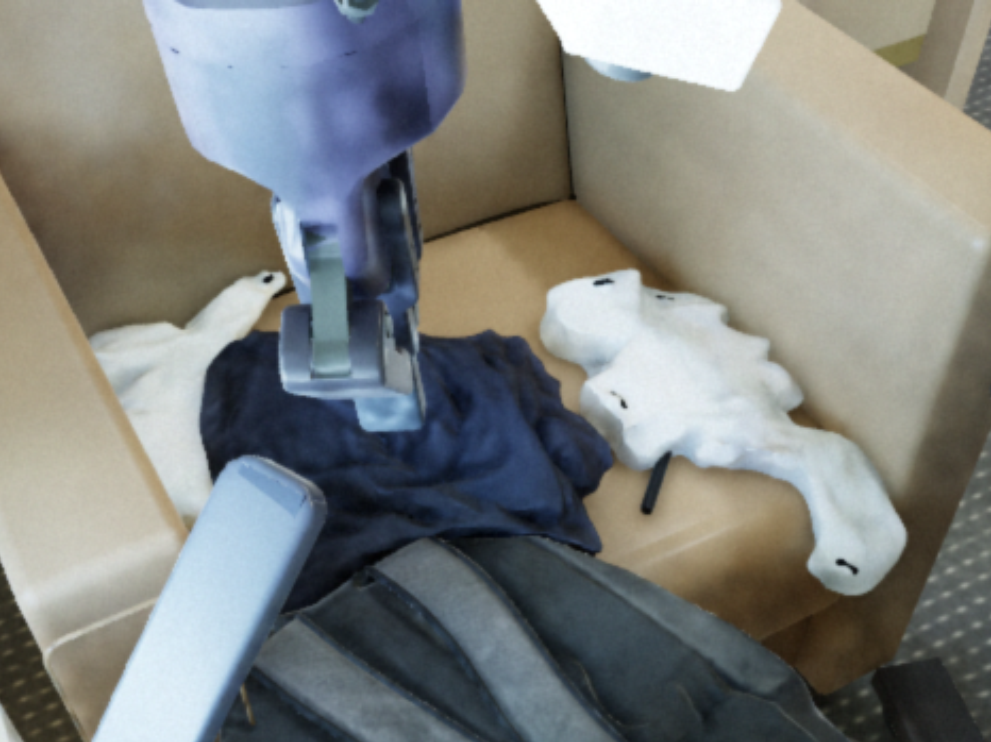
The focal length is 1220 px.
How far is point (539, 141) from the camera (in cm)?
124.8
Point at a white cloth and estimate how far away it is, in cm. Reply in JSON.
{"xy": [707, 385], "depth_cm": 103.4}
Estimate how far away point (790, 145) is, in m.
0.952
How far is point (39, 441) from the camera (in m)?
0.742
